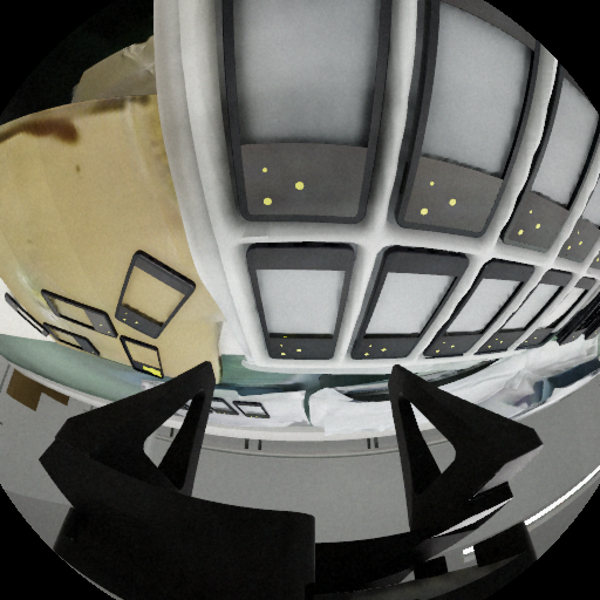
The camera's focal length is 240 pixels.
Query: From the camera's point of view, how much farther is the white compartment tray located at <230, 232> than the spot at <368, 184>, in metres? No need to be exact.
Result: approximately 0.02 m
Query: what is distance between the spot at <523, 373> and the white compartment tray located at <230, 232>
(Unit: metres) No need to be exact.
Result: approximately 0.74 m
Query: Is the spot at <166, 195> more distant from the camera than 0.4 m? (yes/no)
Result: no
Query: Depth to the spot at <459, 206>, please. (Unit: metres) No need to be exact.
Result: approximately 0.12 m
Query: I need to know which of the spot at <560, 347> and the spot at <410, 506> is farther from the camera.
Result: the spot at <560, 347>
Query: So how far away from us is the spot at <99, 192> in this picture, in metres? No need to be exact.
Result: approximately 0.15 m
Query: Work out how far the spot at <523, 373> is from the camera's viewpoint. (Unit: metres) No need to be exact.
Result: approximately 0.43 m
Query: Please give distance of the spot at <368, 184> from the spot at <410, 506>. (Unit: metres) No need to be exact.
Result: approximately 0.16 m
